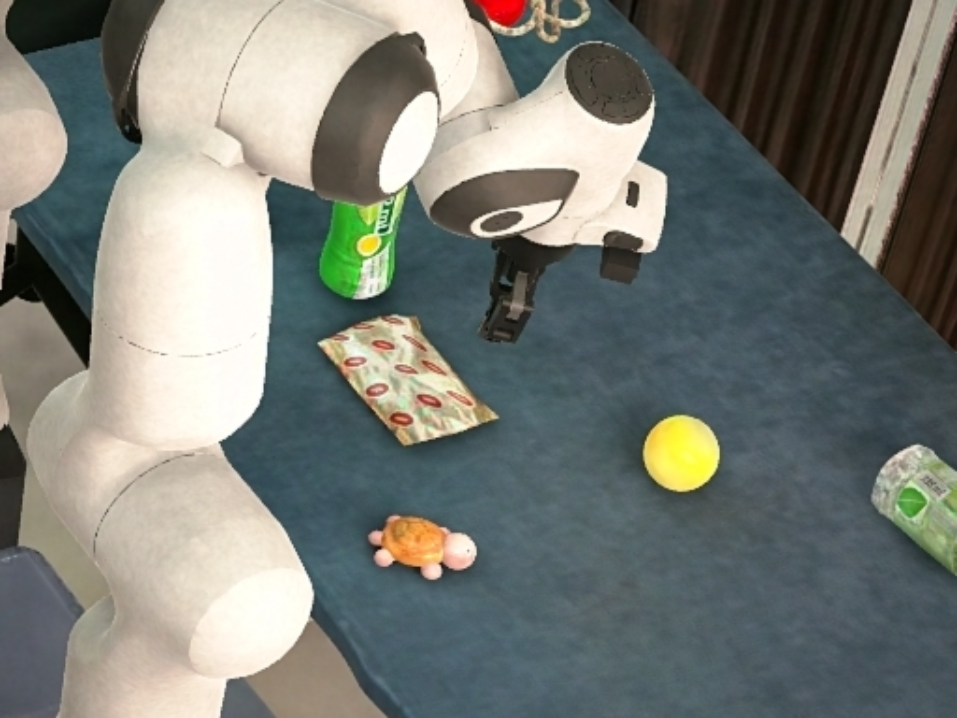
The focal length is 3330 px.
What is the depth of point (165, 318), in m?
2.007
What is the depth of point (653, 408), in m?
2.907
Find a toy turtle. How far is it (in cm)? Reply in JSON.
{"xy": [427, 535], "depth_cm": 269.3}
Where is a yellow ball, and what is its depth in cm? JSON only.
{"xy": [683, 462], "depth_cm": 278.7}
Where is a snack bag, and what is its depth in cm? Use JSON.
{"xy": [400, 358], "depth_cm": 286.1}
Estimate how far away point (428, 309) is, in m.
2.961
